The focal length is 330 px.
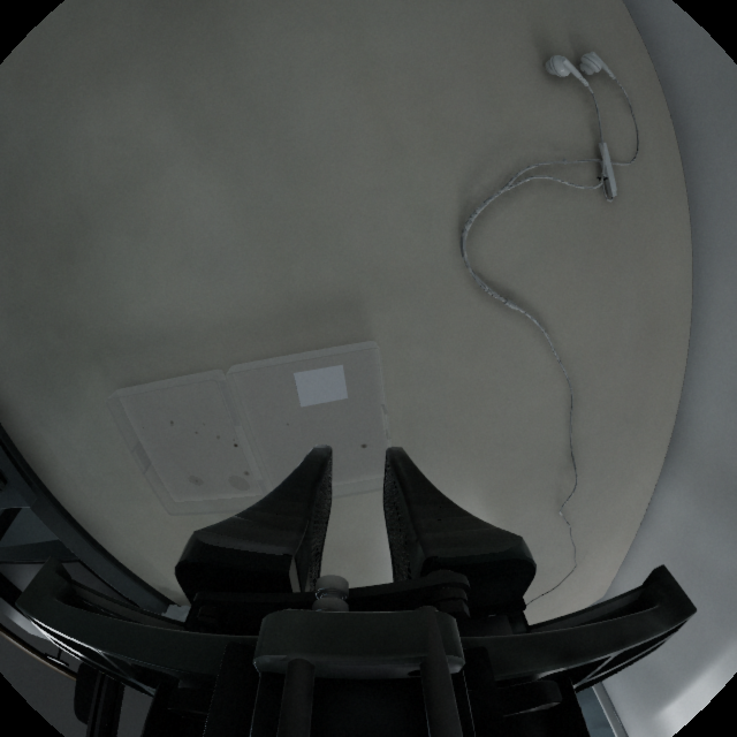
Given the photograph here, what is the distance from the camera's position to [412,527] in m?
0.066

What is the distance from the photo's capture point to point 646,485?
345 millimetres

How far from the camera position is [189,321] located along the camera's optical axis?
0.173 meters

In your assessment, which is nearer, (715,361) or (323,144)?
(323,144)

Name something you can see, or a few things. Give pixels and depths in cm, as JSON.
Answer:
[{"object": "cable", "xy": [508, 304], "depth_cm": 19.1}]

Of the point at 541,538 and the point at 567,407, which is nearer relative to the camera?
the point at 567,407

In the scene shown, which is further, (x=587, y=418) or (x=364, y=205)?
(x=587, y=418)

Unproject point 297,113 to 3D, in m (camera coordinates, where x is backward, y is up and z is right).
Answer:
(-0.135, 0.135, -0.038)

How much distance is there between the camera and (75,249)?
0.139 metres

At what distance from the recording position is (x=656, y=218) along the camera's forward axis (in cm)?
18.3

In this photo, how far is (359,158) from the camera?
15.1cm

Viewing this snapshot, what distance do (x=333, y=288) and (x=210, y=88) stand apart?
142mm

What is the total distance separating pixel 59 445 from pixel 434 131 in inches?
14.43

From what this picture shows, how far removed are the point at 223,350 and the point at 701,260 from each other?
42.7cm

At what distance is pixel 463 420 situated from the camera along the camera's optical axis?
23.0cm

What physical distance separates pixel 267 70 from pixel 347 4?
67 mm

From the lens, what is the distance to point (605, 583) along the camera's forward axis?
519 millimetres

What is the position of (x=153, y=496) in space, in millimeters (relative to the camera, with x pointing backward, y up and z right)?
(-223, -109, -182)
